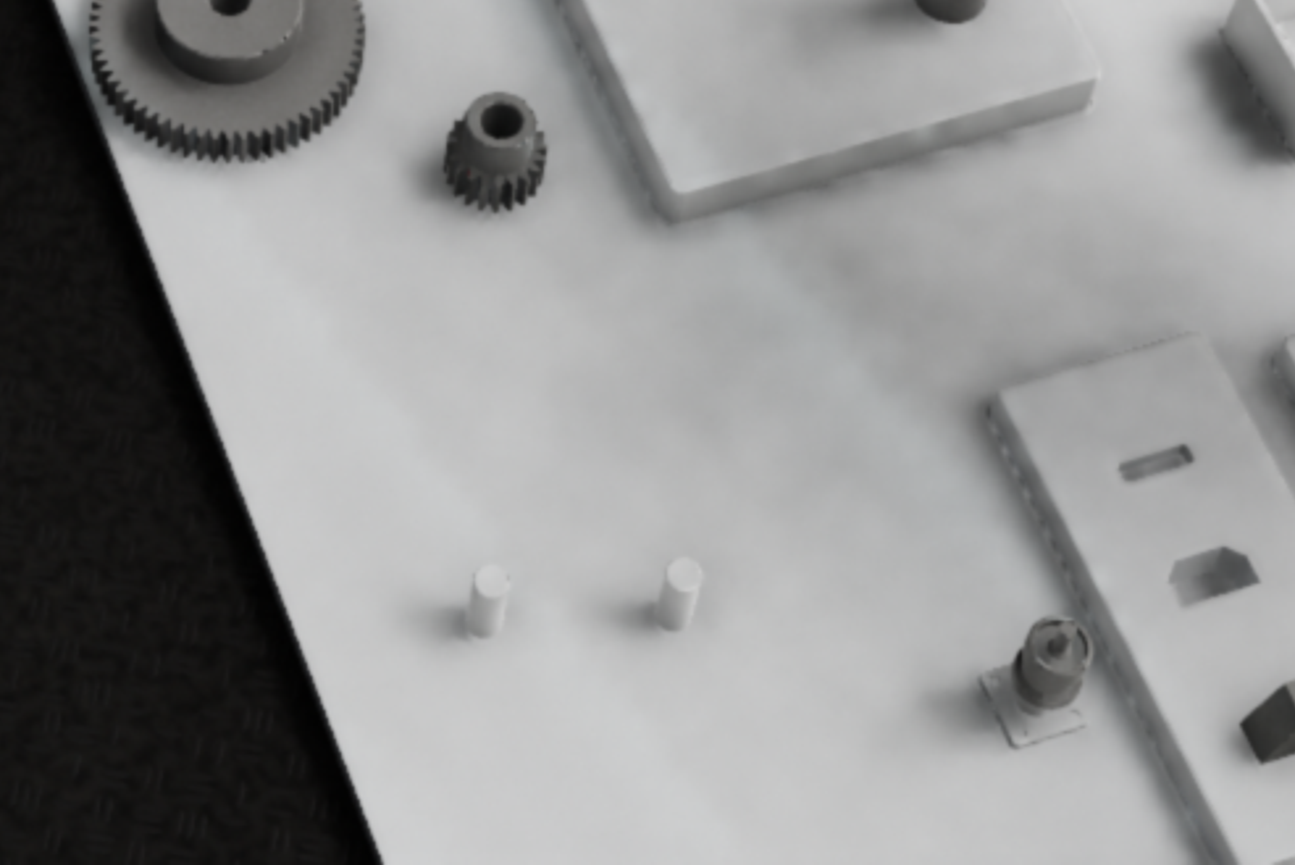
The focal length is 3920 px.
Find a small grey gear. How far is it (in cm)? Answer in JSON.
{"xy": [508, 156], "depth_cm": 86.0}
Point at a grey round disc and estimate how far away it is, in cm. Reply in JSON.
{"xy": [256, 46], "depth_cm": 87.1}
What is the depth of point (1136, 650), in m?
0.808
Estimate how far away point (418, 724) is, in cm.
80.1
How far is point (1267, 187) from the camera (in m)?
0.886
